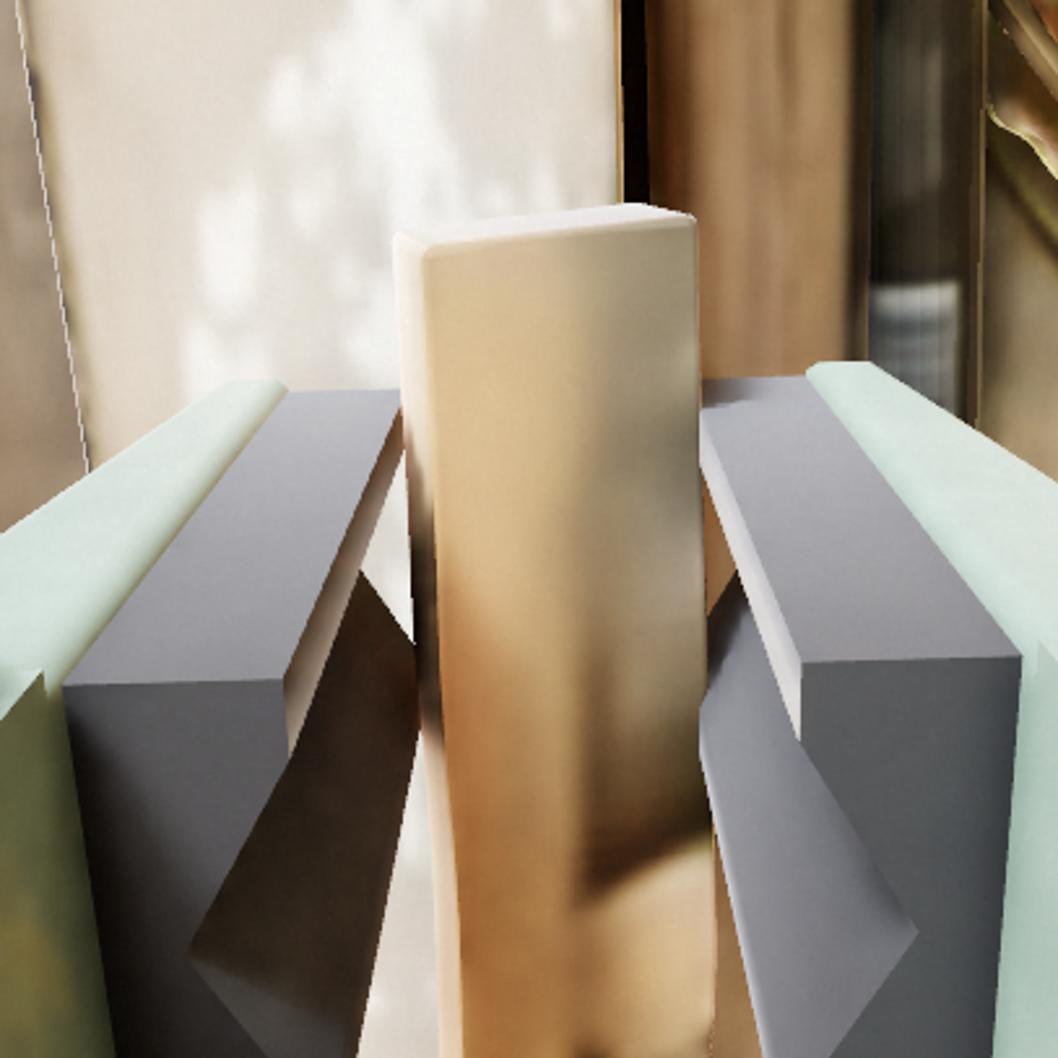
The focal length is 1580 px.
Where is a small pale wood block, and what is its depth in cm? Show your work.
Pixel: (612, 957)
Edge pixels: (421, 731), (698, 724)
Size in the image = √((698 - 421)² + (731 - 724)²) = 277 px
Physical size ≈ 1.7 cm
Distance = focal length × physical size / size in the image = 1580 × 1.7 / 277 = 9.7 cm
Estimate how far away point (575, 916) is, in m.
0.099
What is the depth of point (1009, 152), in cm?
17.8
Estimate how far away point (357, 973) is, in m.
0.070
